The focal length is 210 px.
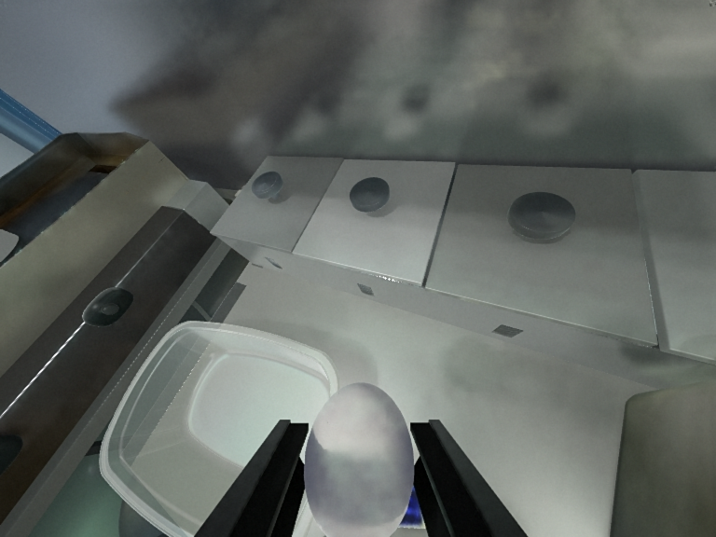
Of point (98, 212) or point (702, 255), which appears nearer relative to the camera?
point (702, 255)

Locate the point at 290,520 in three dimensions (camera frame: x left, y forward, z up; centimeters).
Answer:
(2.0, 6.3, -7.4)

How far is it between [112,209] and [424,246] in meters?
0.495

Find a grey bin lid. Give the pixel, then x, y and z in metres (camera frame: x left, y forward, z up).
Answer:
[268,210], at (0.130, 0.310, 0.084)

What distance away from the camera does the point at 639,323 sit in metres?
0.150

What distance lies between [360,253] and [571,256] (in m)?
0.186

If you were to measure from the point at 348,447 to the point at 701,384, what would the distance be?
24.7 centimetres

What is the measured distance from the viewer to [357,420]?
0.073 meters

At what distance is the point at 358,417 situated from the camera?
0.241 ft

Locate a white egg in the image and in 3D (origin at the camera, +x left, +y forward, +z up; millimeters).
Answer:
(370, 486), at (-4, 65, -66)

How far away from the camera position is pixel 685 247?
0.163m

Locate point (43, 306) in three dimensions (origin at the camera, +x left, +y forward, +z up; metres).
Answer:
(0.455, 0.309, -0.055)

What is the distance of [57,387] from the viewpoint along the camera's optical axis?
0.987 feet

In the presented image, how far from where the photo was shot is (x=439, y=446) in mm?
71

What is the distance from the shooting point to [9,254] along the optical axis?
1.162 ft

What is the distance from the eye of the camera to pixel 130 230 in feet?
1.241

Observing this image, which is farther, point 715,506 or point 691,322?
point 691,322

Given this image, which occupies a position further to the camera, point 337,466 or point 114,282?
point 114,282

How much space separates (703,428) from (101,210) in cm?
68.1
